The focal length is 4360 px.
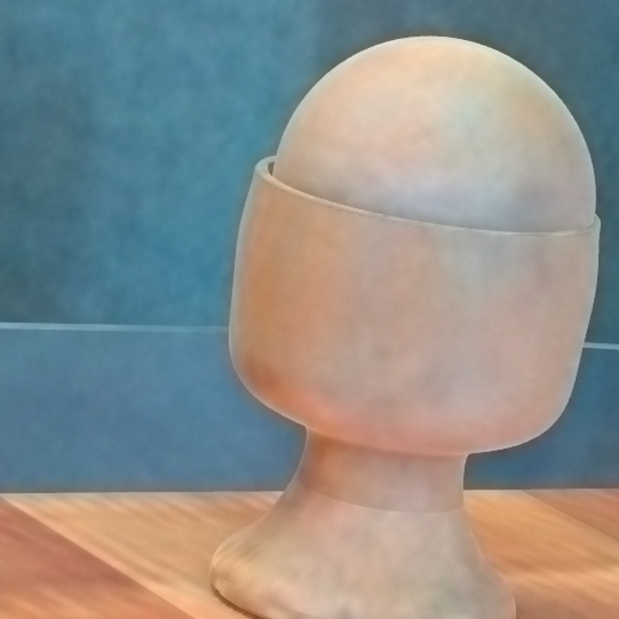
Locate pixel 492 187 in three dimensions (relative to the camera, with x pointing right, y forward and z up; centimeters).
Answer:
(2.3, 55.5, 1.6)

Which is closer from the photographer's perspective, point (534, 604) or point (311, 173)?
point (311, 173)

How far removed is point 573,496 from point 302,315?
11.6 centimetres

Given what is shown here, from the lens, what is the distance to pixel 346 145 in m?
0.558

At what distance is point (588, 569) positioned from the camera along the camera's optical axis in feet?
2.043

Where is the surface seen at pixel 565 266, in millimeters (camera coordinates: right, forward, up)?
(33, 561, 6)

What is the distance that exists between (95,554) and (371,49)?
0.079 m

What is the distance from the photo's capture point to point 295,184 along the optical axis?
56.3 centimetres

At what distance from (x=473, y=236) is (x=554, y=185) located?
1.5cm

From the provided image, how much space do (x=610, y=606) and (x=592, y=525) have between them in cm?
4.3

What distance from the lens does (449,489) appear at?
1.889ft

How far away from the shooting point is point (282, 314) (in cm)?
56.1

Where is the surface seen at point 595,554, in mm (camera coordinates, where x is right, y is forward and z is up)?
(41, 631, -35)

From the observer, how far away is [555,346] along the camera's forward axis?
1.849 ft

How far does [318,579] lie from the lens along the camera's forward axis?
56.9cm

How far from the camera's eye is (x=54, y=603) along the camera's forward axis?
1.851 ft

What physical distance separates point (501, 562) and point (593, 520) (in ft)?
0.116

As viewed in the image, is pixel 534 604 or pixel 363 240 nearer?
pixel 363 240

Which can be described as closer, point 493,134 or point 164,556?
point 493,134

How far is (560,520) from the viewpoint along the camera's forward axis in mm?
648

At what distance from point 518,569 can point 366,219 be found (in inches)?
3.27
